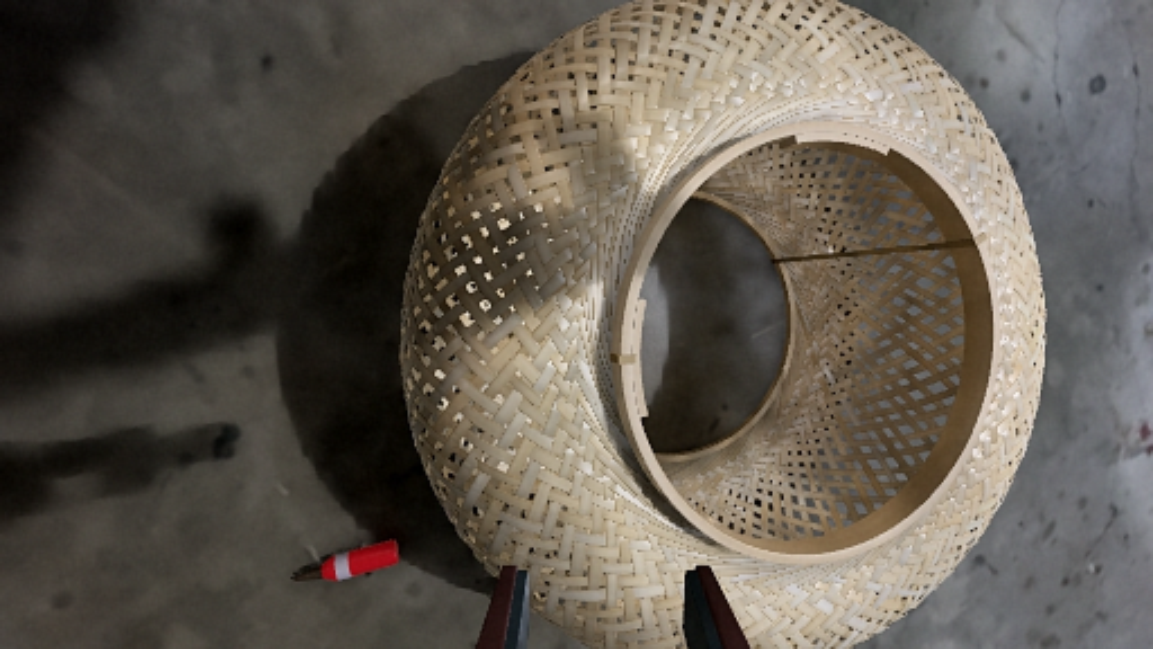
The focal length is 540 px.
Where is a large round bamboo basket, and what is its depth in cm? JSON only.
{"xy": [579, 228], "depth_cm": 25.8}
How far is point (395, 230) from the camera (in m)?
0.403
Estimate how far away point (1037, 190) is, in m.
0.559
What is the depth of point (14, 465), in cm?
35.2
